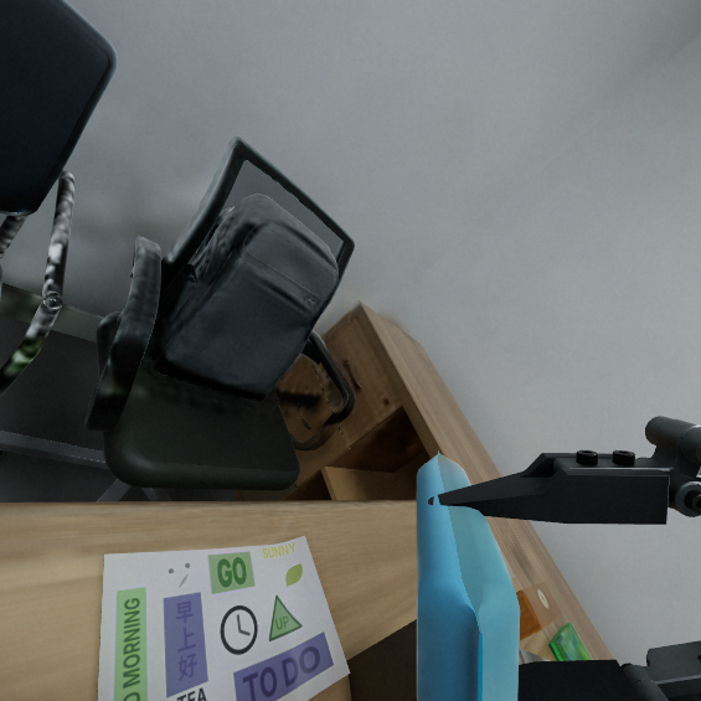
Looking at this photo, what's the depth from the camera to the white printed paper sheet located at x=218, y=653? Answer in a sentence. That's 0.320 metres.
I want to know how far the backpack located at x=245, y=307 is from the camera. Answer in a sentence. The depth is 0.970 metres.
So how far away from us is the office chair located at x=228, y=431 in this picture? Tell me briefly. 1.000 metres, roughly.
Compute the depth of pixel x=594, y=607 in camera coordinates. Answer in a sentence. Pixel x=594, y=607 sits about 1.012 metres away.
